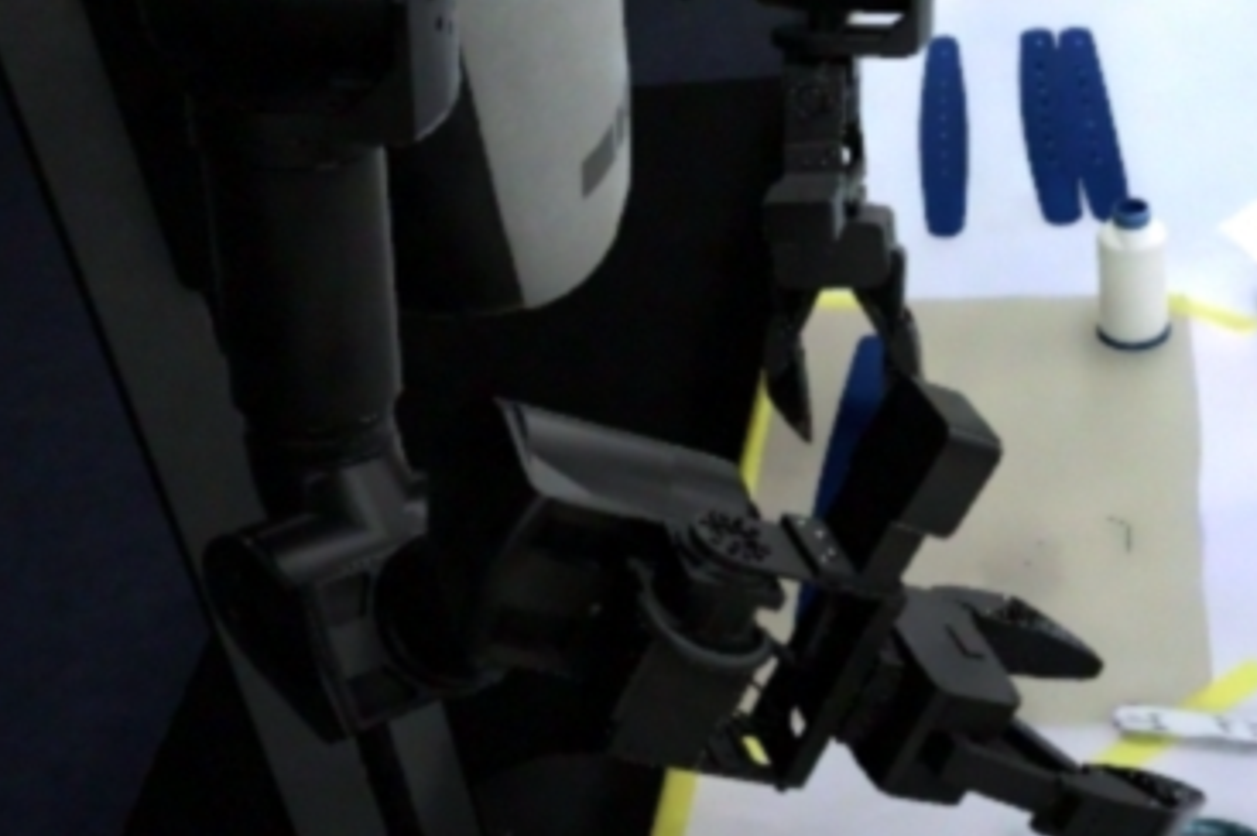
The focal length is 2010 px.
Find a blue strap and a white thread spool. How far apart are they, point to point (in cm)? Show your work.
Blue strap: at (1039, 46), depth ≈ 200.7 cm
White thread spool: at (1142, 272), depth ≈ 152.1 cm
Difference in the image plane ≈ 28.2 cm
Depth difference = 200.7 - 152.1 = 48.6 cm
Total distance = sqrt(difference in the image plane^2 + depth difference^2) = sqrt(28.2^2 + 48.6^2) = 56.2 cm
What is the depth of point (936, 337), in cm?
160.6
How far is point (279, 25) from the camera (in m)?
0.888
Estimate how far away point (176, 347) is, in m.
1.232
